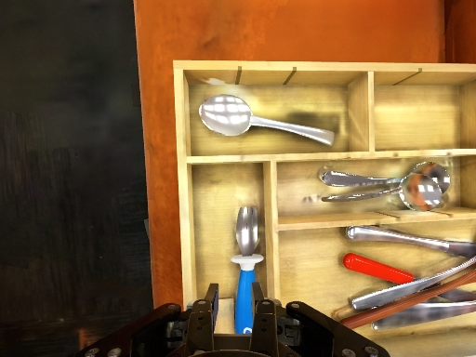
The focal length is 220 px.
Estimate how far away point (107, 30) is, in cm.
76.0
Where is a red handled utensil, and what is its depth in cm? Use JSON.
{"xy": [362, 265], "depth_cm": 22.7}
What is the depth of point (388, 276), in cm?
23.1
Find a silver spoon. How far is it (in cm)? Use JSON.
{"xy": [421, 193], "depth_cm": 23.7}
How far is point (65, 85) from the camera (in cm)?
75.9
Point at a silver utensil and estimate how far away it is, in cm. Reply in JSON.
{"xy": [459, 247], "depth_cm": 24.6}
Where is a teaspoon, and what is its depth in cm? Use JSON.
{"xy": [337, 178], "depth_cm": 22.9}
